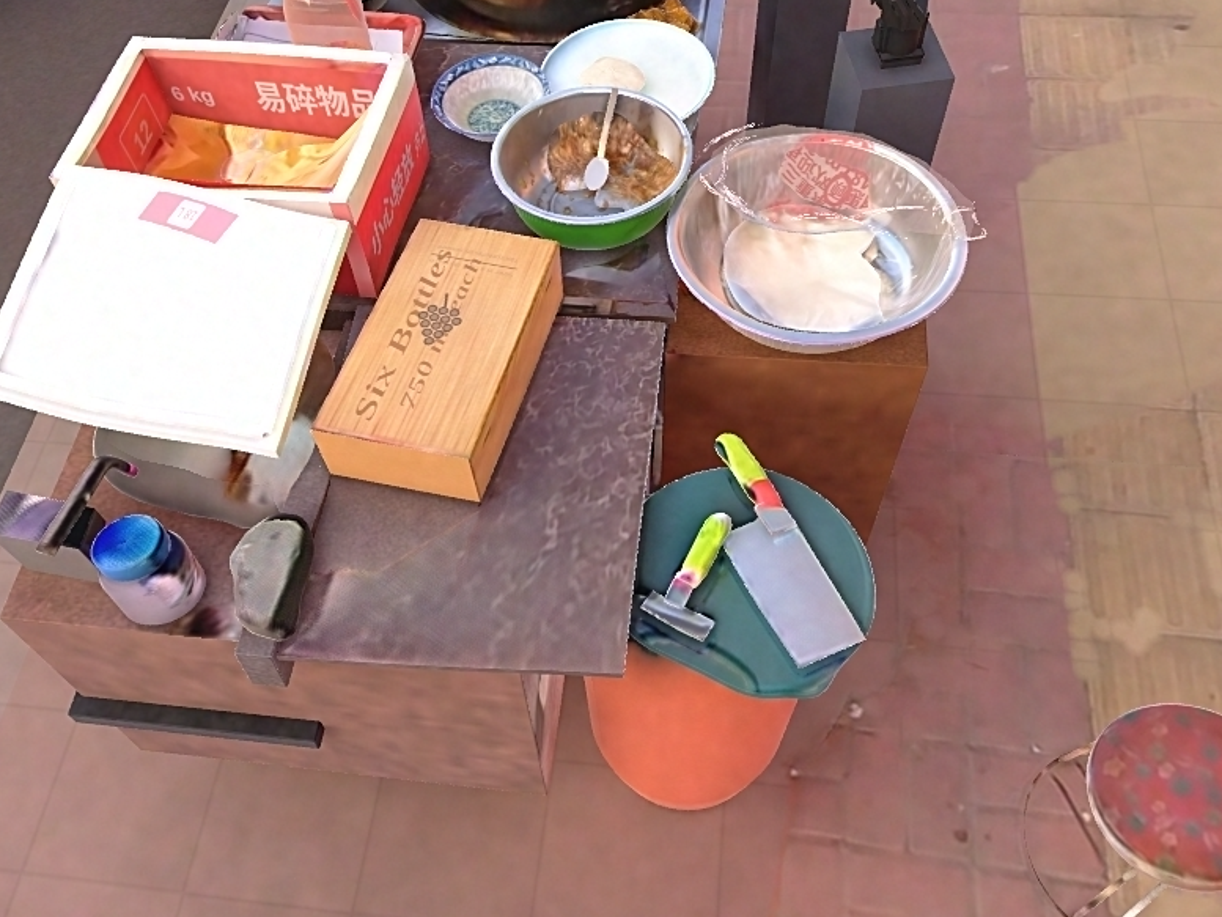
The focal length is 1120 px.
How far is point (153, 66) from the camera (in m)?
1.583
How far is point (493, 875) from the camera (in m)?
1.793
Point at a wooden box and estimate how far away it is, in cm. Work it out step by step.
Pixel: (415, 386)
Edge pixels: (364, 325), (526, 391)
Span in the image = sqrt((526 - 364)^2 + (391 - 325)^2) = 175 px
Actual span: about 21.2 cm
Depth = focal length * actual span / span in the image = 1120 * 21.2 / 175 = 135.7 cm
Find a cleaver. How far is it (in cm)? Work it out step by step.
Pixel: (761, 567)
Edge pixels: (736, 570), (802, 531)
Span in the image = sqrt((802 - 736)^2 + (570 - 531)^2) = 77 px
Actual span: about 9.1 cm
Depth = focal length * actual span / span in the image = 1120 * 9.1 / 77 = 132.4 cm
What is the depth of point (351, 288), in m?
1.509
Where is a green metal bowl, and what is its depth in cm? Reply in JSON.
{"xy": [579, 224], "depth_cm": 142.7}
